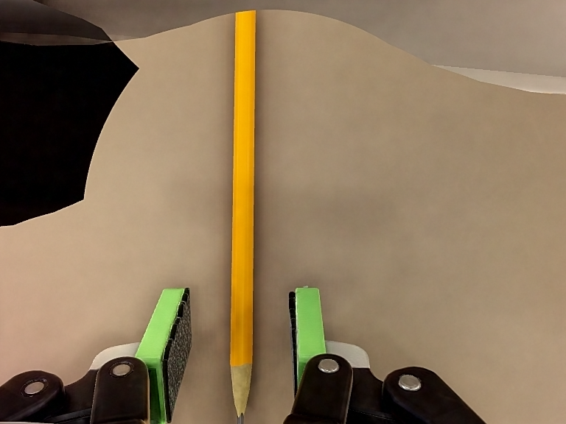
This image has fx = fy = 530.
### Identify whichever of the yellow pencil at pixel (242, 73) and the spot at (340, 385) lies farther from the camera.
yellow pencil at pixel (242, 73)

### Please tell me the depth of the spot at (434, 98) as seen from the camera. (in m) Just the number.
0.196

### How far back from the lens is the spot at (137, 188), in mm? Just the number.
191

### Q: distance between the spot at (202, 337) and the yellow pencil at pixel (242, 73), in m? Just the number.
0.095

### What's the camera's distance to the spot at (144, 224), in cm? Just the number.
18.9

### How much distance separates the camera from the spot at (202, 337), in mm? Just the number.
183

